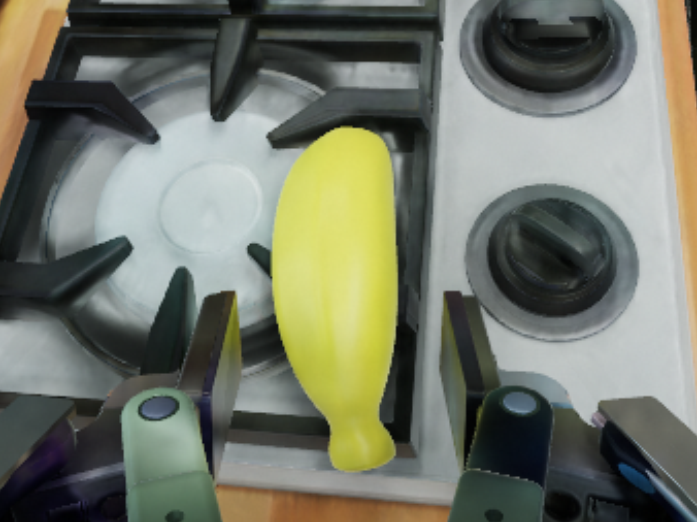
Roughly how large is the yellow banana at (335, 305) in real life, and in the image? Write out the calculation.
True size ≈ 8.6 cm
Edge pixels: (335, 130), (335, 468)
Size in the image = 468 - 130 = 338 px
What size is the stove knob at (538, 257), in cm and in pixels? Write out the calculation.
True size ≈ 3.7 cm
Edge pixels: (487, 257), (618, 257)
Size in the image = 618 - 487 = 131 px
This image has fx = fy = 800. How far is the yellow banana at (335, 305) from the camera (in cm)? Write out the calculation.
Distance = focal length · true size / size in the image = 800 · 8.6 / 338 = 20.4 cm
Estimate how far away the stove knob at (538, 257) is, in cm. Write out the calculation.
Distance = focal length · true size / size in the image = 800 · 3.7 / 131 = 22.6 cm
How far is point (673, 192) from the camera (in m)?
0.255
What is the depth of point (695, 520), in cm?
11.1
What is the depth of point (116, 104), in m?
0.257
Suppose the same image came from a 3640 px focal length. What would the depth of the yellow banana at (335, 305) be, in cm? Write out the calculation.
Distance = focal length · true size / size in the image = 3640 · 8.6 / 338 = 92.6 cm
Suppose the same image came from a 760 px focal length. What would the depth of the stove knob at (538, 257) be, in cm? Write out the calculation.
Distance = focal length · true size / size in the image = 760 · 3.7 / 131 = 21.5 cm
